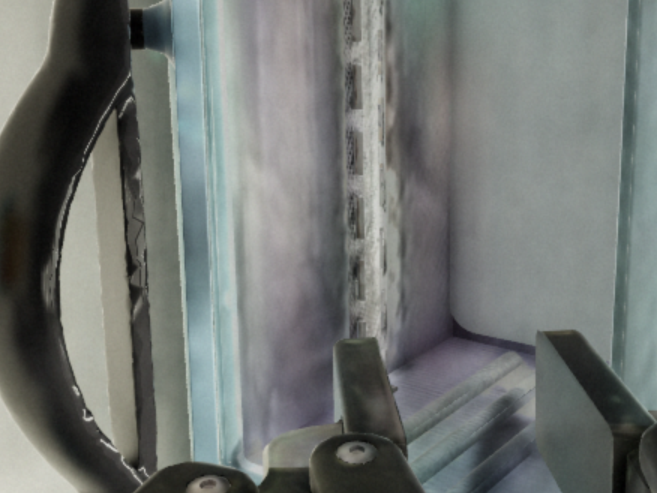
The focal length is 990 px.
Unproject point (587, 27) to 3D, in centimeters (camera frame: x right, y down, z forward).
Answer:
(10.8, -9.2, 41.7)

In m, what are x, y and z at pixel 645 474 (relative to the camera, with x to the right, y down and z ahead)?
(0.039, 0.028, 0.125)

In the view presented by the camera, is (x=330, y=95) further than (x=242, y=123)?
Yes

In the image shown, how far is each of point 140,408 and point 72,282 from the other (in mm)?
162

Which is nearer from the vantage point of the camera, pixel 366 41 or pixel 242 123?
pixel 242 123

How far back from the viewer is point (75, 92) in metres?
0.18

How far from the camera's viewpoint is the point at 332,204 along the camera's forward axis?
1.310 ft

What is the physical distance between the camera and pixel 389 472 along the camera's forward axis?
11.9 centimetres

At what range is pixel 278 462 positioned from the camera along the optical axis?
132 millimetres

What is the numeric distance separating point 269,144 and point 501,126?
13.4 centimetres

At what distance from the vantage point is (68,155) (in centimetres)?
17.6

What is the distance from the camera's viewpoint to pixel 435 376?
0.45m

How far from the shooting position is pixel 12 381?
0.618 feet

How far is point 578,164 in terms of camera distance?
43.4 centimetres

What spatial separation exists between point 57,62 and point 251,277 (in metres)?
0.20

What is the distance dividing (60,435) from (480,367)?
0.969 feet

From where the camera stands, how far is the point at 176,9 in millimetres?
177

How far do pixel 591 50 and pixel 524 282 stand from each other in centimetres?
11.1

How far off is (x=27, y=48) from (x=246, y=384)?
0.15 meters

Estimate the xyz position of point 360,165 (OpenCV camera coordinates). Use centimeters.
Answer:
(1.3, -3.3, 39.8)
